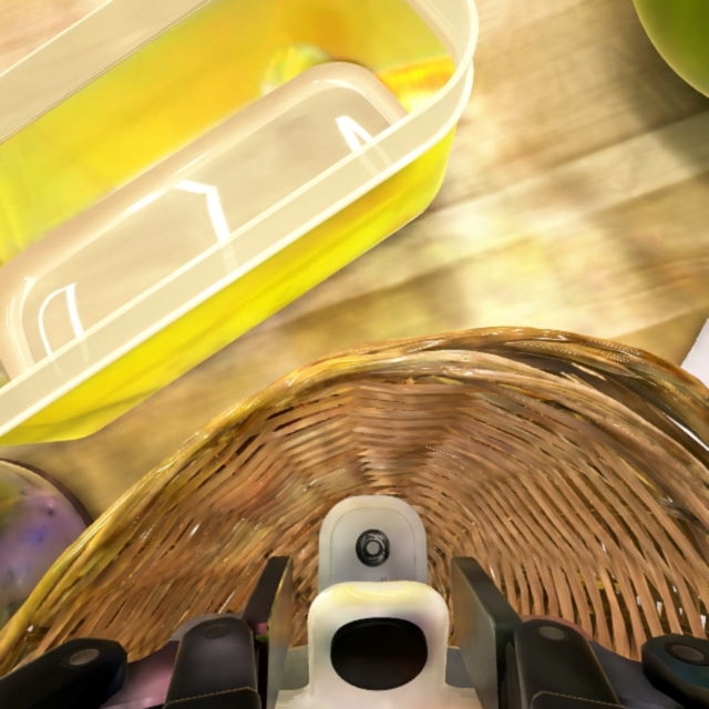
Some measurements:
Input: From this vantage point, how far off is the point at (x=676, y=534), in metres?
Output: about 0.088 m
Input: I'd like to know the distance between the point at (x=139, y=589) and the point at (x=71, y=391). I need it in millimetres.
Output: about 70 mm
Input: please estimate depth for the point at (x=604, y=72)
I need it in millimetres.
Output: about 183 mm
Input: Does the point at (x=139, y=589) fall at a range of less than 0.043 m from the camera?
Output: no
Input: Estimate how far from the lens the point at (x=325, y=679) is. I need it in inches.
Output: about 3.6 in
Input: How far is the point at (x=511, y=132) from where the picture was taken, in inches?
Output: about 7.2 in
